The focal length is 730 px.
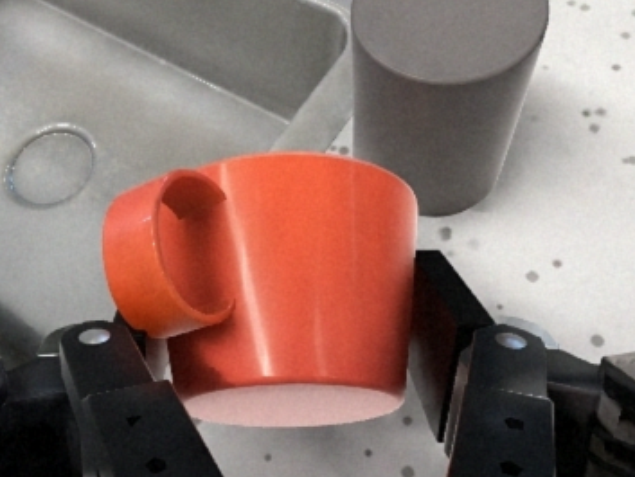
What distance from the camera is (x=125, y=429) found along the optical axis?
83 mm

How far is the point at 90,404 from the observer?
0.288 feet

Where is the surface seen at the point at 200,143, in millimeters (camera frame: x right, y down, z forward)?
(-50, -41, 308)

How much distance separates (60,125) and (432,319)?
0.235m

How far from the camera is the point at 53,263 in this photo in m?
0.288

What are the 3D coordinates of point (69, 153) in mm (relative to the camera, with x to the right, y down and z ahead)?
(-110, -37, 314)

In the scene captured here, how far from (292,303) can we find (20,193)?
220 millimetres

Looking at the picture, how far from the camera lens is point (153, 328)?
0.401 ft

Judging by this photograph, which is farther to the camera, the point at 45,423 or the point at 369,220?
the point at 369,220

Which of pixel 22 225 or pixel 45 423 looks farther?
pixel 22 225

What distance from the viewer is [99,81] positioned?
32.7 centimetres

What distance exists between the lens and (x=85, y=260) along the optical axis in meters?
0.288

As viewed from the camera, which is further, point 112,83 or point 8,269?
point 112,83

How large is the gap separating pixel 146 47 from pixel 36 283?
12.1 centimetres

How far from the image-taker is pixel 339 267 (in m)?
0.132

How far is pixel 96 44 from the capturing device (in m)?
0.337

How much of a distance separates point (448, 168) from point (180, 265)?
0.263ft

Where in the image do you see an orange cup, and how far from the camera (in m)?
[250,279], 0.130 m
